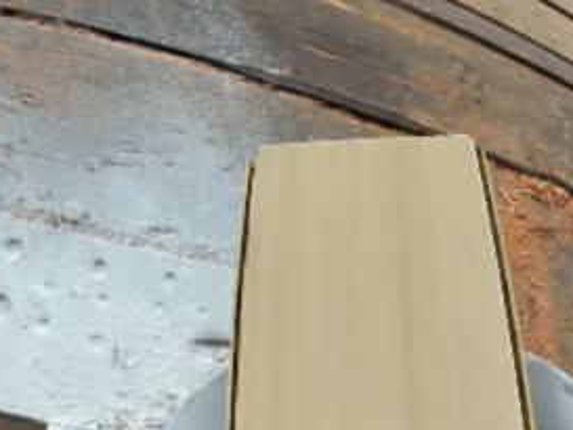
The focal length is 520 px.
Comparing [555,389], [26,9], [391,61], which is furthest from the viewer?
[391,61]

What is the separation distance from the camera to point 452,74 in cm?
44.8

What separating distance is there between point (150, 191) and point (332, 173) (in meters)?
0.20

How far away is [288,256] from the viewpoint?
0.335ft

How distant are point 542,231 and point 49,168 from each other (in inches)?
14.14

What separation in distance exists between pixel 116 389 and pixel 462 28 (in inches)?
18.56

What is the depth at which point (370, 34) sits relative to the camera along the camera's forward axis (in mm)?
435

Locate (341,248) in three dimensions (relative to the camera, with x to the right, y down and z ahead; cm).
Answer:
(1.1, 0.7, 10.1)

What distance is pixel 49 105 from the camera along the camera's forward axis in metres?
0.30

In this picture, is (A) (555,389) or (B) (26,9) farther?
(B) (26,9)

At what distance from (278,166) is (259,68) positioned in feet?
0.90

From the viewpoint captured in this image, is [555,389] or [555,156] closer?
[555,389]

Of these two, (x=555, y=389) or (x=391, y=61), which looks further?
(x=391, y=61)

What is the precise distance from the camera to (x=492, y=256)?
0.310 ft

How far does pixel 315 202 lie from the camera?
0.11 m

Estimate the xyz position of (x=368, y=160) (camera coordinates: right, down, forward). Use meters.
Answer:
(0.017, -0.012, 0.111)

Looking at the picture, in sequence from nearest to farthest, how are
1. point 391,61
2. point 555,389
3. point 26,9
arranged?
point 555,389 < point 26,9 < point 391,61

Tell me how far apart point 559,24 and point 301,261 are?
0.69 metres

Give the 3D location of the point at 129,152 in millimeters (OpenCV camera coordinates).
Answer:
(-94, -37, 301)

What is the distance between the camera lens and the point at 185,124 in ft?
1.06

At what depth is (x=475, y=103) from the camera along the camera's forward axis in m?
0.44

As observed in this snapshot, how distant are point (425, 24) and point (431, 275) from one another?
0.46 metres

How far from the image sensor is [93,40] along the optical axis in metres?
0.34
